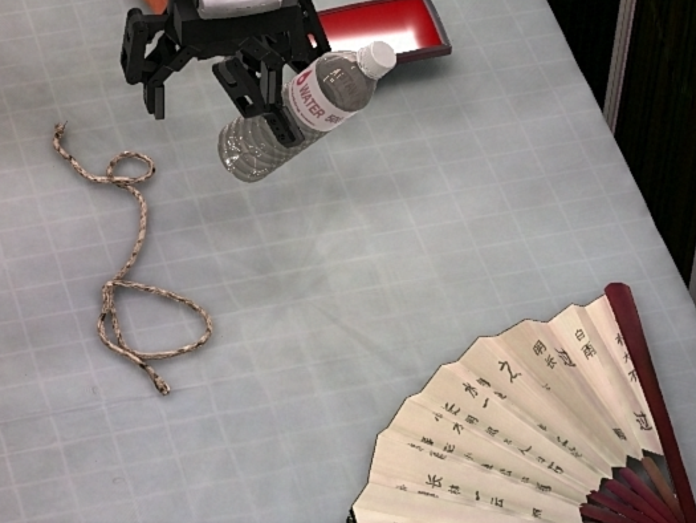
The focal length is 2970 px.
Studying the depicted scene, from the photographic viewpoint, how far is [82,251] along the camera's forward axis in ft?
8.88

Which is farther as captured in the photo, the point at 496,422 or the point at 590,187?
the point at 590,187

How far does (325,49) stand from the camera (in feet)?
8.77

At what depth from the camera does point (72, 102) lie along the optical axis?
2.85 m

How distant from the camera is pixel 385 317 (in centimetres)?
266.5

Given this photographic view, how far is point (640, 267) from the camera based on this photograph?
2.72 meters

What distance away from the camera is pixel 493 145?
283.2cm

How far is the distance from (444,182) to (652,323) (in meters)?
0.25

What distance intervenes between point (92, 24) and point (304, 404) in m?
0.54

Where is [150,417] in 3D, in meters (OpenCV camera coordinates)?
(-0.171, 0.135, 2.568)

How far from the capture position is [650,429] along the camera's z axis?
2.56 m

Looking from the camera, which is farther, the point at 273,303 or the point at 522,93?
the point at 522,93

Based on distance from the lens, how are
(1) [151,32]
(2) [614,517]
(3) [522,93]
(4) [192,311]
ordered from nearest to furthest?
(1) [151,32]
(2) [614,517]
(4) [192,311]
(3) [522,93]

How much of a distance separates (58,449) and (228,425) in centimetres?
14.8

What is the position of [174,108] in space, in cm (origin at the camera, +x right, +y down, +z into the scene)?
(-16.7, -14.7, 285.0)

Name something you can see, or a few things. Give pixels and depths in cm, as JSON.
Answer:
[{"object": "curled beige rope", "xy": [118, 283], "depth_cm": 266.7}, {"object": "cream folding fan", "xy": [576, 442], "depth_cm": 254.9}, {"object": "clear plastic water bottle", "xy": [243, 141], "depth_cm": 267.2}]

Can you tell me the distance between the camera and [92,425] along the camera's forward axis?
255.9cm

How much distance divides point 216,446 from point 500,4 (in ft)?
2.15
